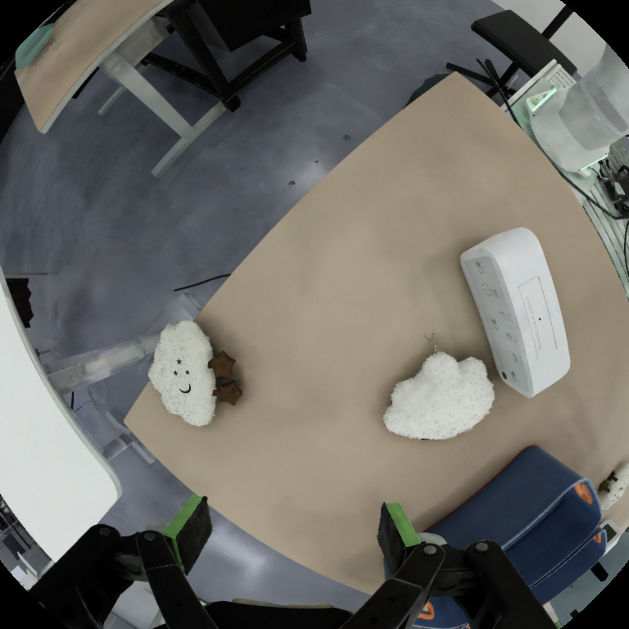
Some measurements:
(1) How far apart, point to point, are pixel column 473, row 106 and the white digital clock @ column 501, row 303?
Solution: 224 mm
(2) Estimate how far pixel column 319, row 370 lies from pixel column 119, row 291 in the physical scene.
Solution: 1421 mm
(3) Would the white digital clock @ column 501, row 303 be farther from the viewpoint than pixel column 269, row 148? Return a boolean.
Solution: false
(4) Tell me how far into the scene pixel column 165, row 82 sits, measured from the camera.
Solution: 1071 mm
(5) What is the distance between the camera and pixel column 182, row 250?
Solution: 1155 mm
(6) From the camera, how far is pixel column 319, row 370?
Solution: 243 mm
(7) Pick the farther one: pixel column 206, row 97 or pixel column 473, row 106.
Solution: pixel column 206, row 97
